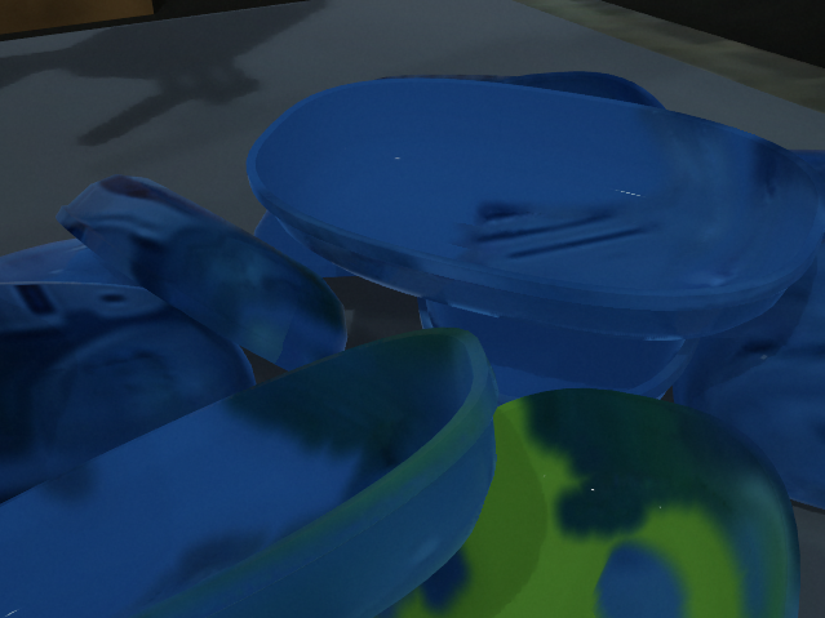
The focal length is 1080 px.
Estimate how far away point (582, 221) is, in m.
0.226
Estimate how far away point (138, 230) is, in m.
0.225
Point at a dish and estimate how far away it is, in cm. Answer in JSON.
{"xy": [455, 229], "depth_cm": 22.8}
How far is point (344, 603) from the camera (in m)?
0.120
